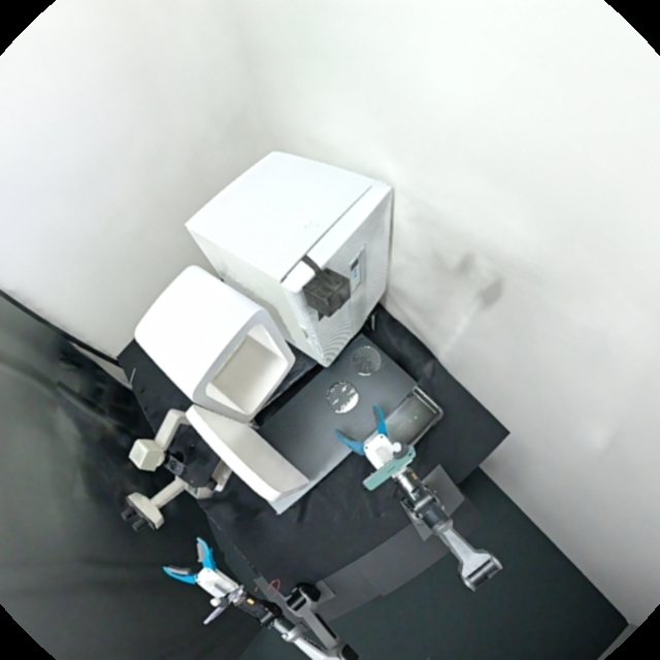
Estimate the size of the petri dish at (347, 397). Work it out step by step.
Physical size ≈ 9.6 cm
Edges: (342, 381), (342, 412)
Size in pixels = 412 − 381 = 31 px
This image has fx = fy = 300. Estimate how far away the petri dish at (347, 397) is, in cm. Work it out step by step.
Depth = focal length × physical size / size in pixels = 300 × 9.6 / 31 = 92.9 cm
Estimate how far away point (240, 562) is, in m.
1.38
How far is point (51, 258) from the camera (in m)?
0.71
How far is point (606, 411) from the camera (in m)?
0.44
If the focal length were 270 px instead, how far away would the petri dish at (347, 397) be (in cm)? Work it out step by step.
Depth = focal length × physical size / size in pixels = 270 × 9.6 / 31 = 83.6 cm
